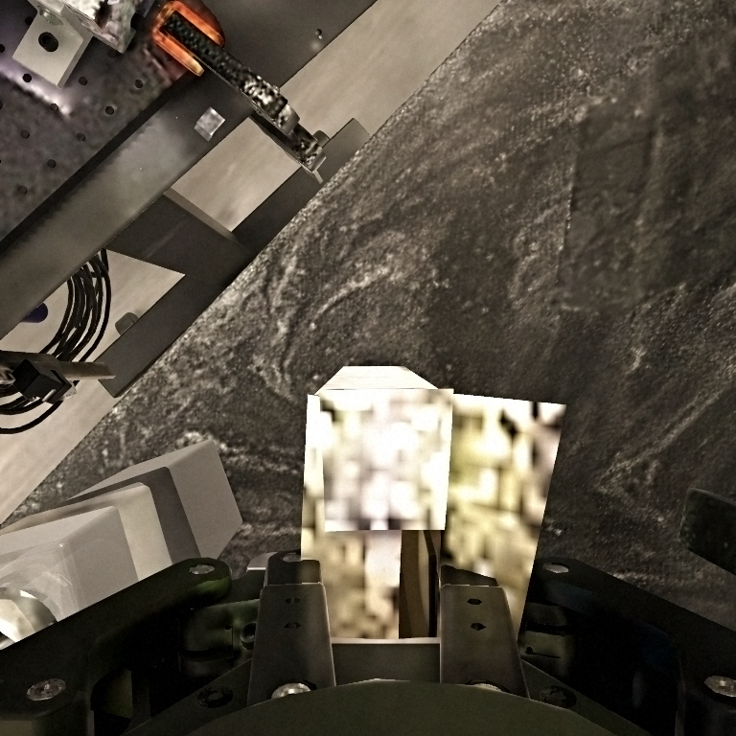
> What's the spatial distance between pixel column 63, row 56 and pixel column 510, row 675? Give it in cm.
44.6
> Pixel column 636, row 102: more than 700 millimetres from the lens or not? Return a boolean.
False
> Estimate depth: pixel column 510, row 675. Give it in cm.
8.7
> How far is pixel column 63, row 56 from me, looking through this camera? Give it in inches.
15.7
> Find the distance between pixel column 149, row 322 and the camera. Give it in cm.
108.2
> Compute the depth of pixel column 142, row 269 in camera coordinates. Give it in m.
1.169
